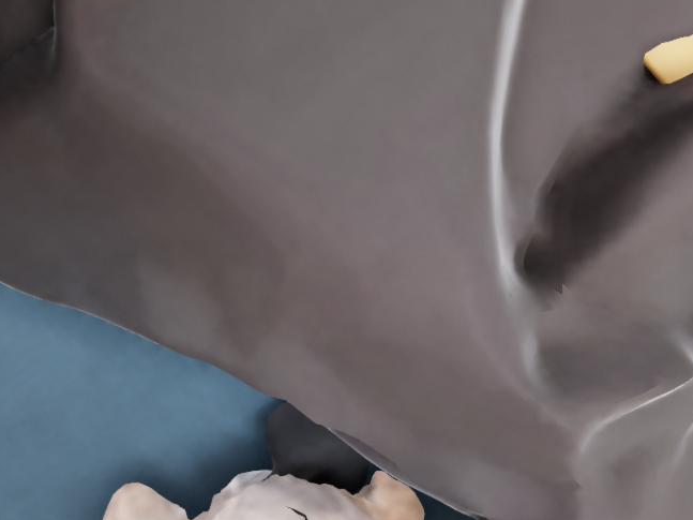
**Question:** What's the range from the camera to pixel (311, 340)?
[A] 3.5 in
[B] 5.4 in
[C] 2.3 in
**Answer:** A

**Question:** Work out how far pixel (256, 123) is from the camera's viewpoint.
[A] 2.7 in
[B] 1.6 in
**Answer:** A

**Question:** Less than 2 in from the camera: is that where pixel (36, 169) is?
[A] No
[B] Yes
**Answer:** A

**Question:** Estimate how far from the lens pixel (438, 389) is.
[A] 2.2 in
[B] 3.7 in
**Answer:** B

**Question:** What's the depth to pixel (154, 287)?
[A] 3.2 in
[B] 2.1 in
**Answer:** A

**Question:** Compute the depth of pixel (271, 386) in camera coordinates.
[A] 0.8 in
[B] 3.6 in
[C] 7.6 in
[D] 1.7 in
**Answer:** B

